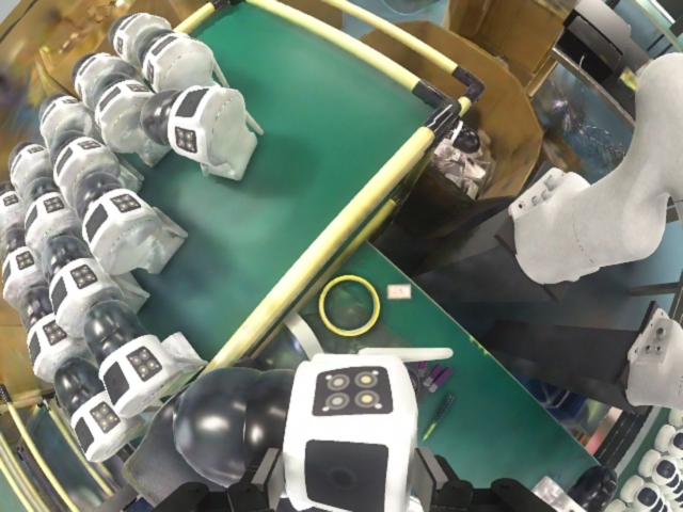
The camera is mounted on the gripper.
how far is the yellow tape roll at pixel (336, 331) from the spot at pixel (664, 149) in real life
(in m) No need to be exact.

About 0.45 m apart.

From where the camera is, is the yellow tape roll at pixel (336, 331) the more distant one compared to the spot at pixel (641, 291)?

no

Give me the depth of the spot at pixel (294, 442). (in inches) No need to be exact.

I'd say 5 in.

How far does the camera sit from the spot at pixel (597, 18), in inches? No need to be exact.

Roughly 22 in.

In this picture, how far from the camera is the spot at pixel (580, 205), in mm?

The camera is 304 mm from the spot at pixel (580, 205).

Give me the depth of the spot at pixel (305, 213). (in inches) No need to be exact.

17 in from the camera.

